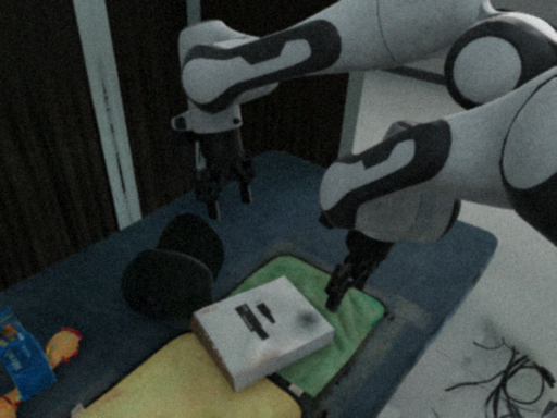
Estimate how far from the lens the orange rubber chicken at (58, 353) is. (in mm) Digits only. 844
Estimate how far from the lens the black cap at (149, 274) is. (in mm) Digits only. 926
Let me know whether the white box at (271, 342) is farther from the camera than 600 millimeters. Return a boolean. true
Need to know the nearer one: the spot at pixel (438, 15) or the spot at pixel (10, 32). spot at pixel (438, 15)
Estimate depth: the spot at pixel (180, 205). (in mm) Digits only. 1284
